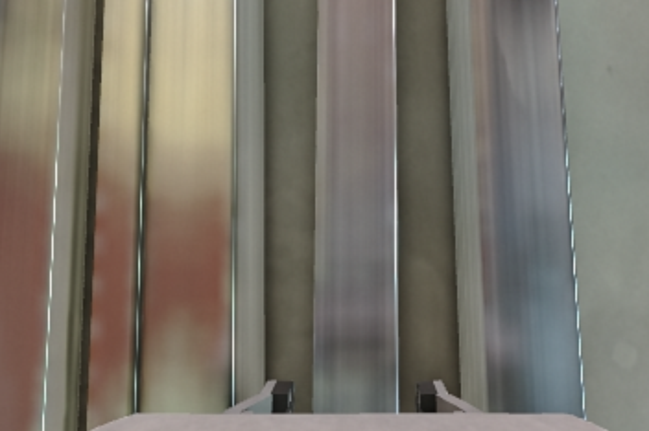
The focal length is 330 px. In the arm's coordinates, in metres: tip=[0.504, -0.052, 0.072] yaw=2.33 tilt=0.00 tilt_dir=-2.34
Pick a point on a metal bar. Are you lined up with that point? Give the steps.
Metal bar: at (338, 389)
Spot straight below the gripper: (355, 387)
Gap right in the image: about -0.010 m
Gap up in the image: about -0.002 m
Image right, in the arm's axes = (cos(yaw), sin(yaw)) = (cos(2.33), sin(2.33)) = (-0.688, 0.725)
Image up, in the arm's axes = (-sin(yaw), cos(yaw)) = (-0.725, -0.688)
Move = gap right * image right + gap up * image up = -0.010 * (-0.688, 0.725) + (-0.002) * (-0.725, -0.688) = (0.008, -0.006) m
New position = tip + move = (0.504, -0.052) + (0.008, -0.006) = (0.512, -0.058) m
Length of the move = sqrt(0.008^2 + (-0.006)^2) = 0.010 m
Lined up (within 0.02 m)? 0.010 < 0.02, so yes
